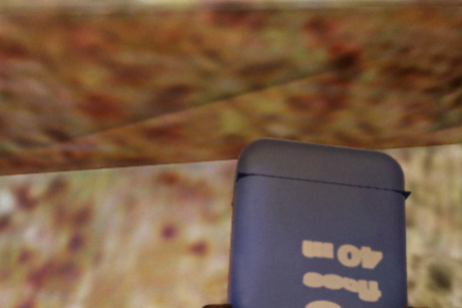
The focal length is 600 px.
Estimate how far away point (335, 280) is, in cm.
12.1
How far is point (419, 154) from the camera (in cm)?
22.9
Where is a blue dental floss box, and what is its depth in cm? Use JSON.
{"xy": [335, 235], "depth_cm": 12.6}
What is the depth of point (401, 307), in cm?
12.1
